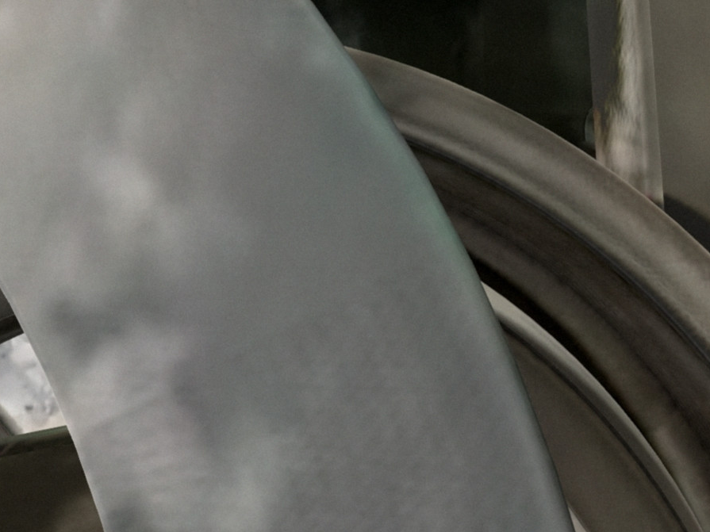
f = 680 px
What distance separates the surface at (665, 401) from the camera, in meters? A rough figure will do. 0.16 meters from the camera.
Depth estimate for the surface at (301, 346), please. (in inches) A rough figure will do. Roughly 3 inches.
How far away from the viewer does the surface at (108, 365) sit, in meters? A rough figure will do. Approximately 0.07 meters.
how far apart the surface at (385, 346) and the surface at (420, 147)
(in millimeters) It's about 85 millimeters.
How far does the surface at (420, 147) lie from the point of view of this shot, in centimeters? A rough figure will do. 14 centimeters from the camera.
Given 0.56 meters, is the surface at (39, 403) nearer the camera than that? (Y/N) N.
